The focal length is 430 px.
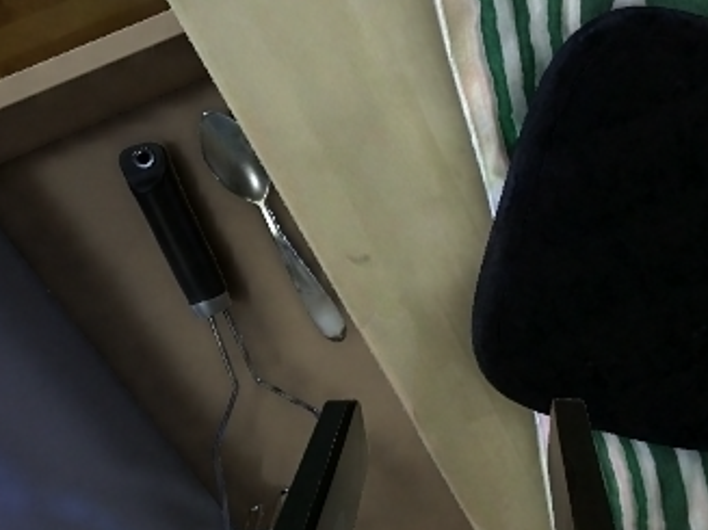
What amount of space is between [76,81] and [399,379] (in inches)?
8.72

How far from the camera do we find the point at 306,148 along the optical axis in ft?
0.533

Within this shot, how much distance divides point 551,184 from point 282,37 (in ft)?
0.337

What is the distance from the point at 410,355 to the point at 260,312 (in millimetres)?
227

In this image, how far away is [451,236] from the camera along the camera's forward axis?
0.165 m

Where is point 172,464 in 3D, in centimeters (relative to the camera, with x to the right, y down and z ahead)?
(-12.6, 15.5, 43.7)

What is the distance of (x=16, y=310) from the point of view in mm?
382

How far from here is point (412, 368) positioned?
0.610 ft

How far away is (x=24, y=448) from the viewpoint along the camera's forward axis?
1.150 feet

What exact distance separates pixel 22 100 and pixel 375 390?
11.74 inches

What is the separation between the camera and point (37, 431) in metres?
0.361

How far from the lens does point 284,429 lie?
42.8cm

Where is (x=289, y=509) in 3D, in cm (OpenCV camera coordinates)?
(-0.7, 4.0, 8.4)

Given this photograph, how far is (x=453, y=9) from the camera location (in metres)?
0.120
